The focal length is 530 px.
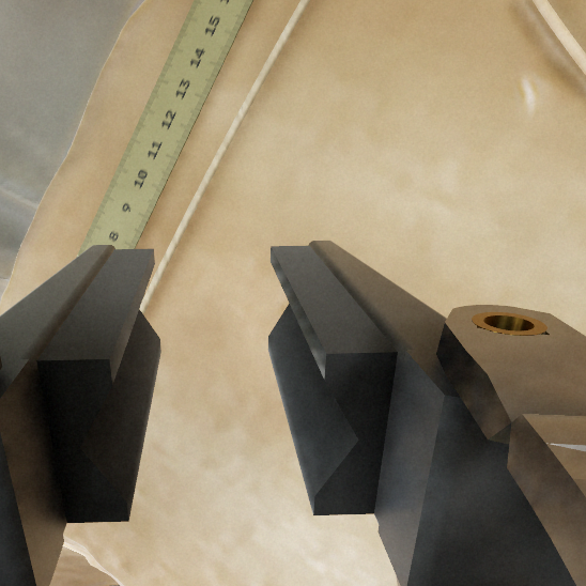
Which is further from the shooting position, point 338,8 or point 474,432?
point 338,8

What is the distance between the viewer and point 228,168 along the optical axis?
0.566ft

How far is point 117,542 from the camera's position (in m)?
0.158

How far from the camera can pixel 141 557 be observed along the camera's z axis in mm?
156

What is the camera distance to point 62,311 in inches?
2.54

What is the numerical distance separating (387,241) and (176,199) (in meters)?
0.067

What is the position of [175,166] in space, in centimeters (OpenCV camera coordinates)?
(-3.9, -3.9, 17.7)

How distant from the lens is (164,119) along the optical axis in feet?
0.585

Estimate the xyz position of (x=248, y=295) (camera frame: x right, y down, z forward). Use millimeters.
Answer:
(-14, 2, 164)

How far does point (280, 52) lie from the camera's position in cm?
17.5

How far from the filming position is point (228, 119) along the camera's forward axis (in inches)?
6.90

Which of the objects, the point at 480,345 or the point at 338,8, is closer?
the point at 480,345

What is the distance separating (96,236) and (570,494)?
172 mm

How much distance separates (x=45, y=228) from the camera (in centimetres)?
18.5

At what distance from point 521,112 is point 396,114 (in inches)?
1.21

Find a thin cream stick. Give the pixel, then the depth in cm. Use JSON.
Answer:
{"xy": [247, 101], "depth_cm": 17.1}

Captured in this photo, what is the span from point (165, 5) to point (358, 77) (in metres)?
0.070

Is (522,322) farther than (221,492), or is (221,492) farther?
(221,492)
